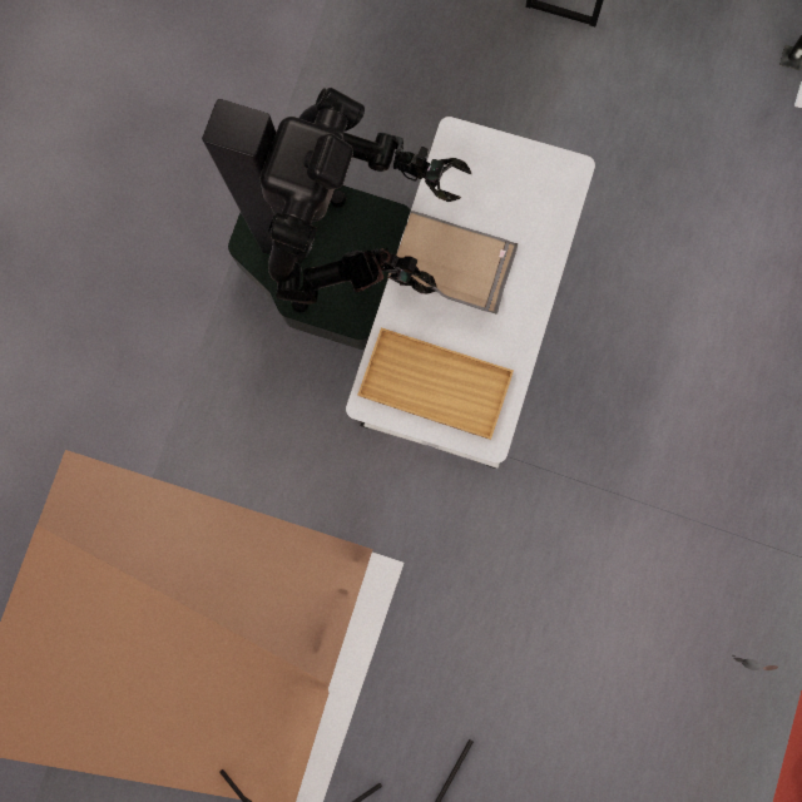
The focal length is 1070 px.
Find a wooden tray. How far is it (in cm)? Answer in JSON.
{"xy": [429, 386], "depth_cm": 380.9}
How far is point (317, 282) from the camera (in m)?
3.619
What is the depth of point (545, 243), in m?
3.888
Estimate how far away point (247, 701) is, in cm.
440.5
